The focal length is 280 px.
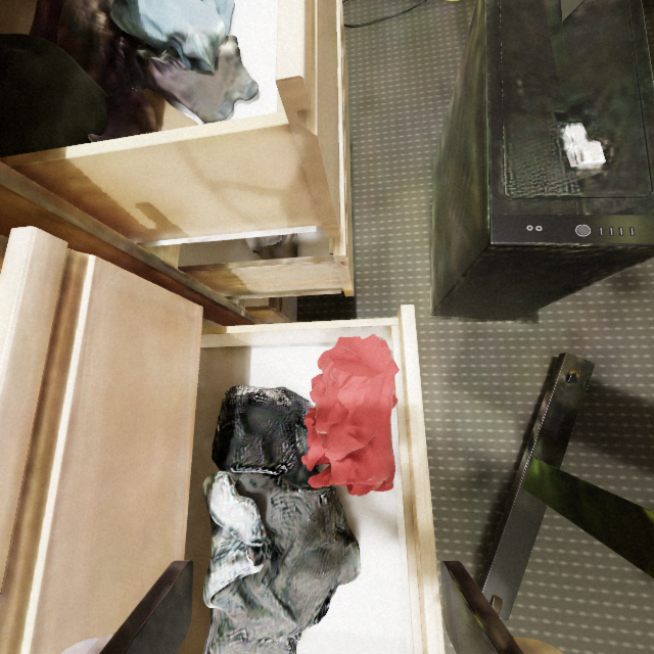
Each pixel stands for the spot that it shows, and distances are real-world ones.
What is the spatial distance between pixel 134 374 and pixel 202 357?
0.357m

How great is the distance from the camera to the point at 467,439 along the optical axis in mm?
785

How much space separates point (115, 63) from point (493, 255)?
0.604m

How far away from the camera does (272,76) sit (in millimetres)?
412

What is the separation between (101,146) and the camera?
246 mm

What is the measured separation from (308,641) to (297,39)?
2.563ft

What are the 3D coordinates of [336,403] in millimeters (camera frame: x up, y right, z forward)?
(-96, 12, 355)

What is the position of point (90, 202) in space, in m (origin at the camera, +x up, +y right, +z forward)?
(0.138, -0.262, 0.313)

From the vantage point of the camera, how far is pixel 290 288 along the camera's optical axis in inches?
23.18

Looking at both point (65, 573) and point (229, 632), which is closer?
point (65, 573)

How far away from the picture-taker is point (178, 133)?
0.772 feet

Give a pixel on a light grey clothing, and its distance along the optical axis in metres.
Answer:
(243, 554), 0.391 metres

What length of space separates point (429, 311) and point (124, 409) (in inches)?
30.62

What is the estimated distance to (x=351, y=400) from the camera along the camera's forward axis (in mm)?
348

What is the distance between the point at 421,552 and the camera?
333 millimetres

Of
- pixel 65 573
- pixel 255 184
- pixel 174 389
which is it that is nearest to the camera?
pixel 65 573

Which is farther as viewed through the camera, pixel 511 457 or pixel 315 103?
pixel 511 457

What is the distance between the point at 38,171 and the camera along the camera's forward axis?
0.267 m
